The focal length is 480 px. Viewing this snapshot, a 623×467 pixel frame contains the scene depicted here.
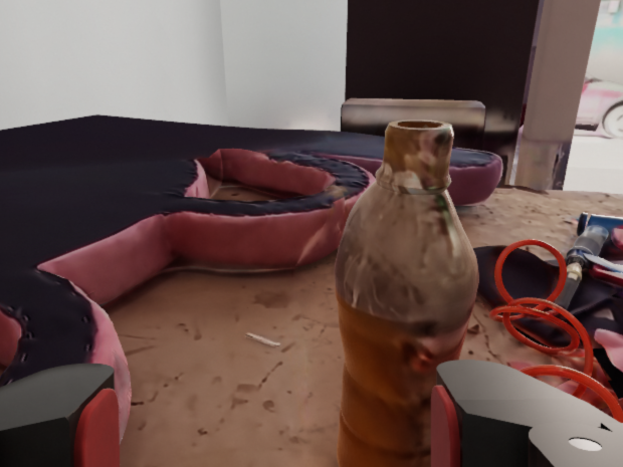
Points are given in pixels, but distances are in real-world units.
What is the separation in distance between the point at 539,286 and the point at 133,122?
3.933ft

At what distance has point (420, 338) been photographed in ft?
0.83

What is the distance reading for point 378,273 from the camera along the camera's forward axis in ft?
0.79

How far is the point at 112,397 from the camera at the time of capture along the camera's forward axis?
0.467 feet

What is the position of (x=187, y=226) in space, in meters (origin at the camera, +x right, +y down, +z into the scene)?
(-0.173, -0.010, 0.663)

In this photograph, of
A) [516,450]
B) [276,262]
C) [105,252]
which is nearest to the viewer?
[516,450]

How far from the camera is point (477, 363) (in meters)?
0.16

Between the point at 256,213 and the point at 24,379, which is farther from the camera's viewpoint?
the point at 256,213

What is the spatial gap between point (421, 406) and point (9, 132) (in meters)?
1.35

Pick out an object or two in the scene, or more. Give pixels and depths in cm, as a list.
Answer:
- orange coiled air hose (600,389): 36.8 cm

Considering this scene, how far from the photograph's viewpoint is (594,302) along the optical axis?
23.79 inches

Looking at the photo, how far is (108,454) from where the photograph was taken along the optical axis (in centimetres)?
13.8

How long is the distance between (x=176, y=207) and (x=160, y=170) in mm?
245

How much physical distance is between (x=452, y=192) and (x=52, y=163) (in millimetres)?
787

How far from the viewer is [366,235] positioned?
247 millimetres

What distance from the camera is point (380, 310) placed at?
0.811 feet

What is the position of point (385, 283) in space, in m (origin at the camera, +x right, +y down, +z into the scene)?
(0.037, 0.025, 0.240)

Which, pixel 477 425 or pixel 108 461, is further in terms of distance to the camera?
pixel 108 461
